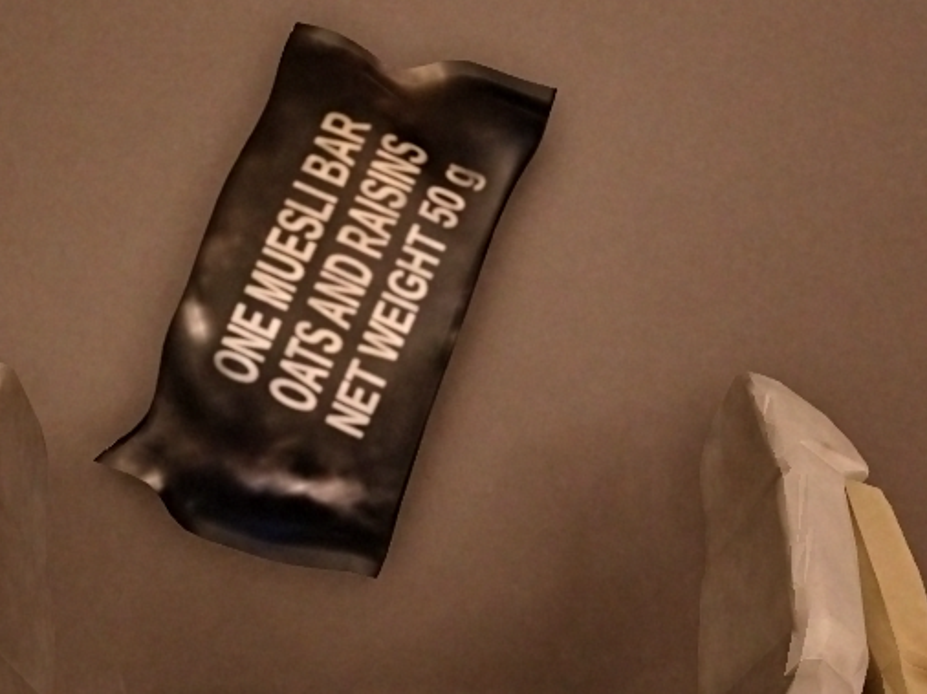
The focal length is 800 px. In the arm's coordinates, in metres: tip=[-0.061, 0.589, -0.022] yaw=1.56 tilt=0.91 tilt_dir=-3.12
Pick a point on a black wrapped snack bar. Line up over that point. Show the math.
Black wrapped snack bar: at (314, 409)
Where the gripper would land: (379, 368)
Error right in the picture ≈ -0.013 m
Error up in the picture ≈ -0.008 m
Picture right, in the arm's axes = (cos(yaw), sin(yaw)) = (cos(1.56), sin(1.56)) = (0.011, 1.000)
Picture up, in the arm's axes = (-sin(yaw), cos(yaw)) = (-1.000, 0.011)
Move = error right × picture right + error up × picture up = -0.013 × (0.011, 1.000) + (-0.008) × (-1.000, 0.011) = (0.008, -0.013) m
New position = tip + move = (-0.061, 0.589) + (0.008, -0.013) = (-0.053, 0.576) m
Length of the move = √(0.008² + (-0.013)²) = 0.015 m
Lined up to begin with (within 0.02 m)? 0.015 < 0.02, so yes
